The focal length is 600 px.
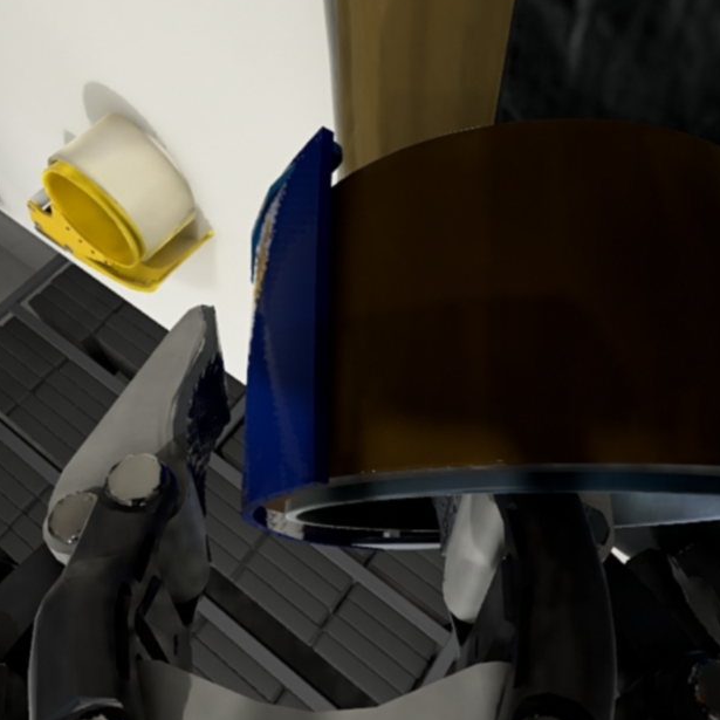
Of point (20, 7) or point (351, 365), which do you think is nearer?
point (351, 365)

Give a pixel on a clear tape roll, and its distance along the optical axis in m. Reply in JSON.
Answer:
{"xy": [121, 145], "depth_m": 0.340}

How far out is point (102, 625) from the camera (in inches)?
2.42

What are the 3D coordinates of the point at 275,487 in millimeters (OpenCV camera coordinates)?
(-12, 18, 83)

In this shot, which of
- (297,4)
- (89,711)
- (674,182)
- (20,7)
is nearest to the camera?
(89,711)

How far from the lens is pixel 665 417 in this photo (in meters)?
0.07

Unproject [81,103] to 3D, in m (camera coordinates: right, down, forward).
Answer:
(-0.177, -0.163, 0.371)

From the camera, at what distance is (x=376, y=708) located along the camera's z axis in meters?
0.06

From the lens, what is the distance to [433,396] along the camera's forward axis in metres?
0.07

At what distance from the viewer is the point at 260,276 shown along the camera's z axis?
0.10 metres

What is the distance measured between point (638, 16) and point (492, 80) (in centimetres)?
3.2

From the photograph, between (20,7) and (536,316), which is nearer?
(536,316)

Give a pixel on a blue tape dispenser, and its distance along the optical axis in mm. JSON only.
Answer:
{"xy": [300, 323], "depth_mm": 85}

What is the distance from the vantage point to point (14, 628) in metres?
0.08

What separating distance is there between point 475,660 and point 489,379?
0.139ft

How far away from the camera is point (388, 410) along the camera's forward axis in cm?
7.4

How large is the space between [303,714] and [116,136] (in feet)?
1.16

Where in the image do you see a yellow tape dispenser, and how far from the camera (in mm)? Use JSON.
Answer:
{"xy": [73, 224], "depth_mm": 390}

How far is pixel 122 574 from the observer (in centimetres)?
6.9
